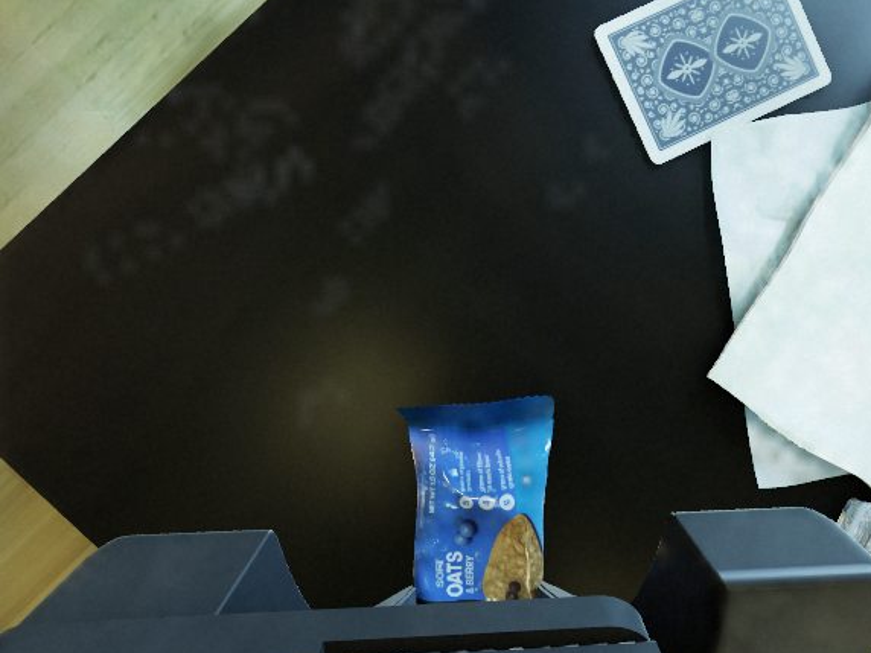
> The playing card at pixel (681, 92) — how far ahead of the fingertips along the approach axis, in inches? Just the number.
3.6
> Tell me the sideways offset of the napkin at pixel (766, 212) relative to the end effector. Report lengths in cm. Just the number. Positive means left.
-12.9
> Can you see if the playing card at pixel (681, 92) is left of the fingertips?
no
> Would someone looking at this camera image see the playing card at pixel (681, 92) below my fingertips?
no
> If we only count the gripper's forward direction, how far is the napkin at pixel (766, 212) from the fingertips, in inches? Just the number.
3.0
